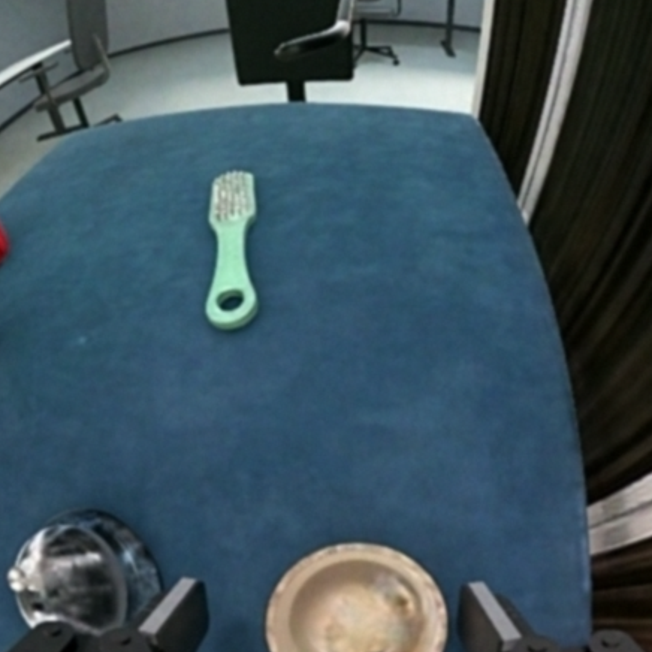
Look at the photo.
Comparing the spot at pixel (207, 181) with the green foot file brush near (241, 214), the nearer to the camera is the green foot file brush near (241, 214).
Along the camera's viewing axis, the spot at pixel (325, 624) is 4.9 inches out.
Comparing the spot at pixel (603, 316) and the spot at pixel (615, 504), the more distant object is the spot at pixel (603, 316).
In the real scene, the green foot file brush near (241, 214) and the spot at pixel (580, 362) are separated by 17.5 inches, point to point.
For the spot at pixel (485, 380) versus the spot at pixel (580, 362), closer to the camera is the spot at pixel (485, 380).
The image puts the spot at pixel (163, 613) at a depth of 3.4 inches.
Between the spot at pixel (207, 181) and the spot at pixel (485, 380), the distance is 11.2 inches.
